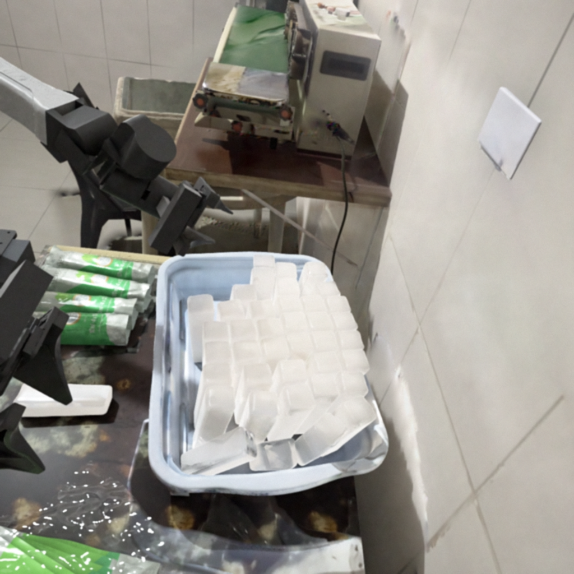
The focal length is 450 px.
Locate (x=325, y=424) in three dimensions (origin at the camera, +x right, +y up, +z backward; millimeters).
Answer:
(54, -188, -618)

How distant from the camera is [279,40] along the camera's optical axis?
122.2cm

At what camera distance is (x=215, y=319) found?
2.912 ft

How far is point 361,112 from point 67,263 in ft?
2.343

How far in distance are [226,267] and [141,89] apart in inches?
43.85

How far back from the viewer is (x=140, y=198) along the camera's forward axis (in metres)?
0.622

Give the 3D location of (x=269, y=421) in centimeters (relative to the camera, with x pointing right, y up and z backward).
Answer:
(-2.4, -18.6, -62.0)

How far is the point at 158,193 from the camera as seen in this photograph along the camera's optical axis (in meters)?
0.628

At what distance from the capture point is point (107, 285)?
0.863 meters

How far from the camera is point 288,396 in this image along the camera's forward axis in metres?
0.629

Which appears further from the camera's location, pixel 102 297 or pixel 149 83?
pixel 149 83

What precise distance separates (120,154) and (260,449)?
448mm

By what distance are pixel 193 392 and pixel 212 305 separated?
157 mm

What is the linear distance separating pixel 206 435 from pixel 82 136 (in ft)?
1.424

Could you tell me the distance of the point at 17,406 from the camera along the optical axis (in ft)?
1.152

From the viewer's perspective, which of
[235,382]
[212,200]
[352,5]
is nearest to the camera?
[212,200]

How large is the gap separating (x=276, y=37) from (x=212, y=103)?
0.471 m

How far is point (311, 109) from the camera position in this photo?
1.018 metres

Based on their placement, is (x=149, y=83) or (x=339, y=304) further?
(x=149, y=83)

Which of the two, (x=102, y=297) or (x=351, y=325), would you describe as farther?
(x=102, y=297)

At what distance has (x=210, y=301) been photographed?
73.2cm

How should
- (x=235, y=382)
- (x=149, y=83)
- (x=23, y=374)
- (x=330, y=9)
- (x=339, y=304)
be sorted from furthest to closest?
(x=149, y=83) > (x=330, y=9) > (x=339, y=304) > (x=235, y=382) > (x=23, y=374)

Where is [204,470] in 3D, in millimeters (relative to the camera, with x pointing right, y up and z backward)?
(-114, -254, -623)
